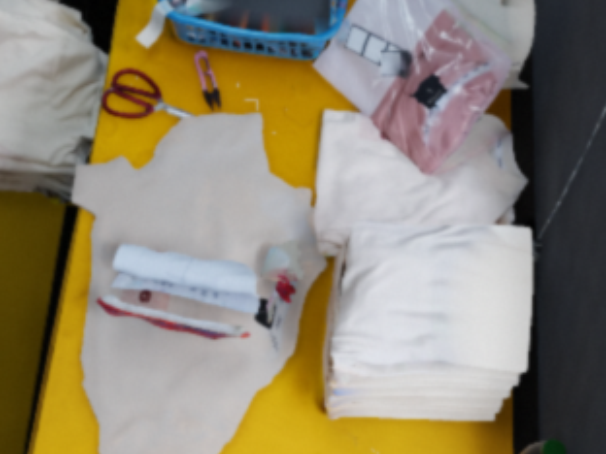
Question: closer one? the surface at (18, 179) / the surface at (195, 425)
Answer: The surface at (195, 425).

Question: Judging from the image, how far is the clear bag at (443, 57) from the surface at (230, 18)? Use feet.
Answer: 1.2 feet.

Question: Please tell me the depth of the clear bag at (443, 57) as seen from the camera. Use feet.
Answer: 6.7 feet.

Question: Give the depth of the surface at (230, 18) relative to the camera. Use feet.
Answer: 7.0 feet.

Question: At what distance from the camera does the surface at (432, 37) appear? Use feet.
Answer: 6.7 feet.

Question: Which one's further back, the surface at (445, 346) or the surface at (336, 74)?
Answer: The surface at (336, 74).

